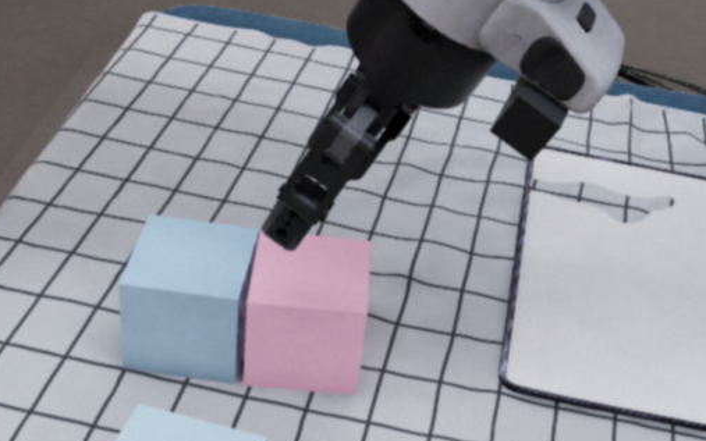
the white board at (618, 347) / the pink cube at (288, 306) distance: 24.1cm
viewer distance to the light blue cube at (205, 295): 64.9cm
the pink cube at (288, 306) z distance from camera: 64.9cm
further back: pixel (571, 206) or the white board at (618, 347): Pixel (571, 206)
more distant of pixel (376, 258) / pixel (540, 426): Pixel (376, 258)
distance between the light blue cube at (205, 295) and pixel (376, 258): 18.6cm
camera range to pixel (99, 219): 81.1cm
